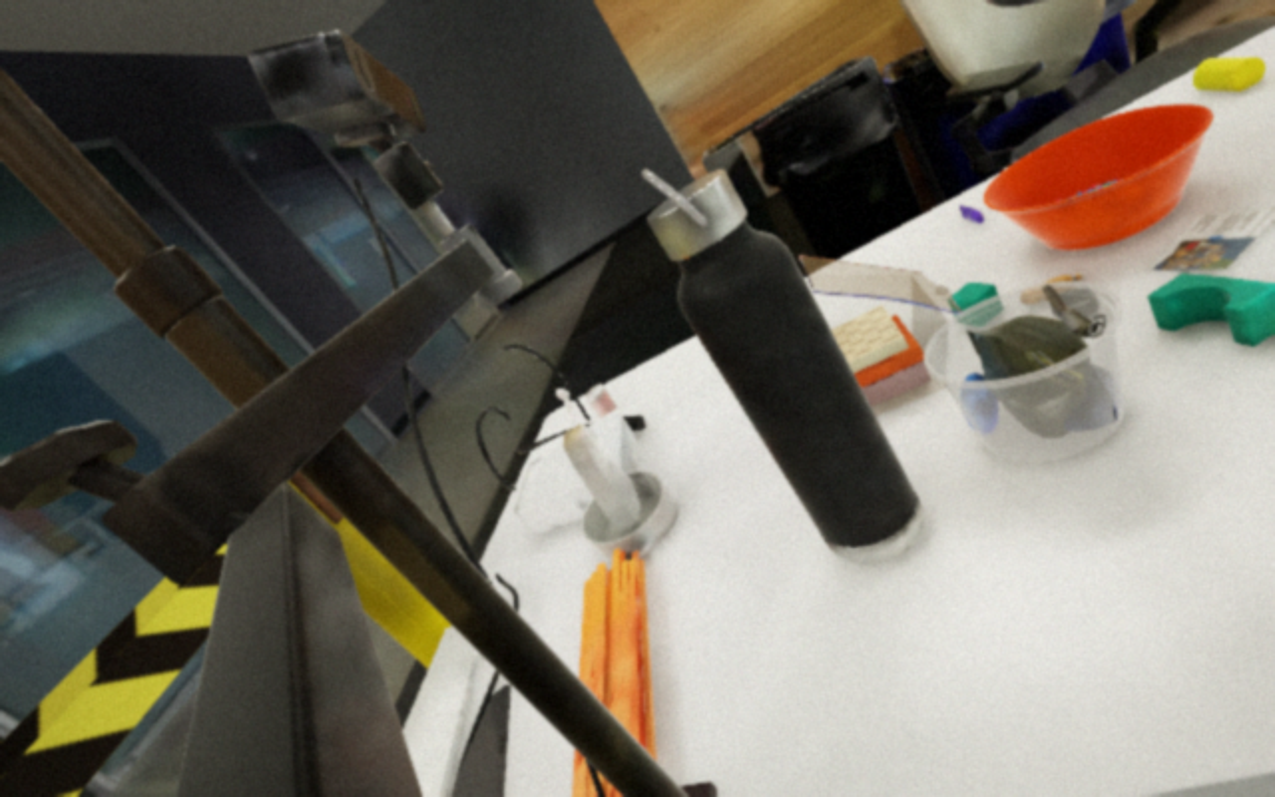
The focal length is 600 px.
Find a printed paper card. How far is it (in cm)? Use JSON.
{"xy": [1238, 232], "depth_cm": 47.3}
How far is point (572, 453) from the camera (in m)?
0.59
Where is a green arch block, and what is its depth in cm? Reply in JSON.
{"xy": [1230, 307], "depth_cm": 38.2}
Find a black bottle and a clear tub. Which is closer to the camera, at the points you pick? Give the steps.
Black bottle: pixel (748, 277), depth ≈ 32.8 cm
Clear tub: pixel (1015, 415), depth ≈ 38.8 cm
Comparison: 32.8 < 38.8
Closer to the camera: black bottle
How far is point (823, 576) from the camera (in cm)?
43.3
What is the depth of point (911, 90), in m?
1.69
